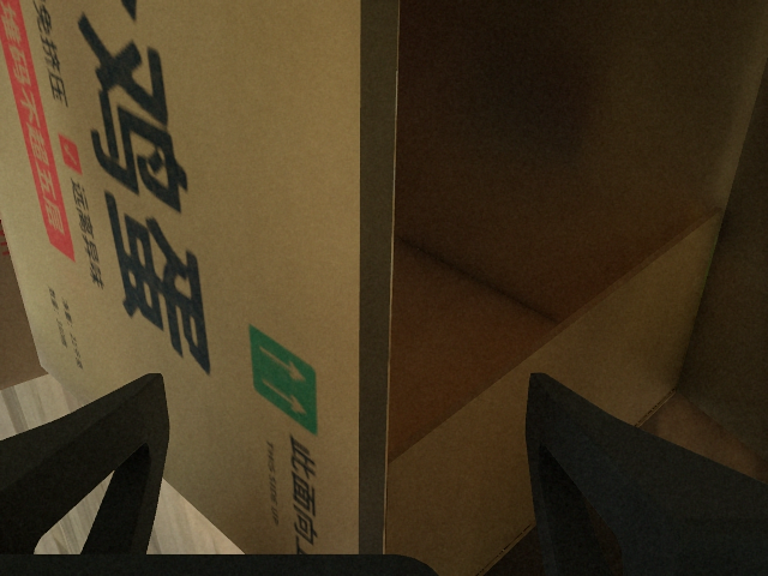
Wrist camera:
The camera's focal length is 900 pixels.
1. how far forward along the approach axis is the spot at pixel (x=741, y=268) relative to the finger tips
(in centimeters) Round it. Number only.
35
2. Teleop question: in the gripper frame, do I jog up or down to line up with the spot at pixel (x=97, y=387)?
down
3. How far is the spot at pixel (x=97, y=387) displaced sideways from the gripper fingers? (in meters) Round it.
left by 0.18
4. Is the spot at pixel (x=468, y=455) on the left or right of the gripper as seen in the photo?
right
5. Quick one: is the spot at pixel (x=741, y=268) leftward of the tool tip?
no
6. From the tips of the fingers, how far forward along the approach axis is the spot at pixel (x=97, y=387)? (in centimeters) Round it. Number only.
33
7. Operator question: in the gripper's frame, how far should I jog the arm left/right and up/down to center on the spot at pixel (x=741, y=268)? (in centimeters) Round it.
right by 23, down by 15
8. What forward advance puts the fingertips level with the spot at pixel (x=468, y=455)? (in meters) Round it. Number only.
0.20
